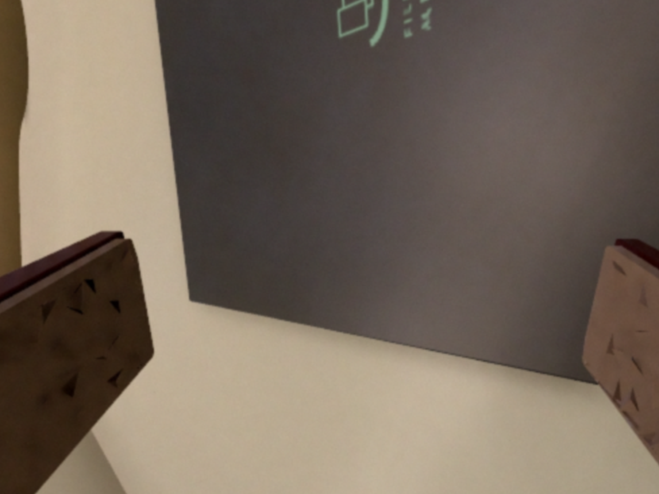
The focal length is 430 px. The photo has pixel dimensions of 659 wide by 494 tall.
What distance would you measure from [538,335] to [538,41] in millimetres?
91

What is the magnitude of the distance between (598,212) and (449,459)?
0.119 metres

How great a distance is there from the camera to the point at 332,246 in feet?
0.641

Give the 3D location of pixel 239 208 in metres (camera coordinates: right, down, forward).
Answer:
(-0.047, -0.021, 0.243)

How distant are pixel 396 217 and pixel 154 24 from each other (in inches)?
9.31

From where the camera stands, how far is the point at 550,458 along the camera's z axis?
144 millimetres

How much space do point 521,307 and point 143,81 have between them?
0.301m

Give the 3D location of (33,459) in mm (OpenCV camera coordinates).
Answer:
(-34, 25, 53)

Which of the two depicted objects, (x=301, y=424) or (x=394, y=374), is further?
(x=301, y=424)

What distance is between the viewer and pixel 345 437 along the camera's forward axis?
8.65 inches

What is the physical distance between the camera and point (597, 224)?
11.7 cm

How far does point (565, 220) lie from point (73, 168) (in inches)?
18.03

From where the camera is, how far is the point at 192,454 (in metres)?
0.348

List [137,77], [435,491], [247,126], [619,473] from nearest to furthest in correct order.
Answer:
[619,473], [435,491], [247,126], [137,77]

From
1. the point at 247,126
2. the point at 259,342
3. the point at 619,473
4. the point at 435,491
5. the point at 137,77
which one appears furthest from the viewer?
the point at 137,77

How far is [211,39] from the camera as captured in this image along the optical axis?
242 millimetres

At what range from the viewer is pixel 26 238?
611 mm

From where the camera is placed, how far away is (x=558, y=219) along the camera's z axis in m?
0.125

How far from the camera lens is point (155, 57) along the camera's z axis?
307mm

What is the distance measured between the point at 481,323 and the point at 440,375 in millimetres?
38

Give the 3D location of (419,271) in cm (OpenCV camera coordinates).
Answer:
(3.6, 1.0, 16.3)

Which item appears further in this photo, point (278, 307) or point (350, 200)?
point (278, 307)

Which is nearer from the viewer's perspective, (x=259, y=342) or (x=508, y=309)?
(x=508, y=309)
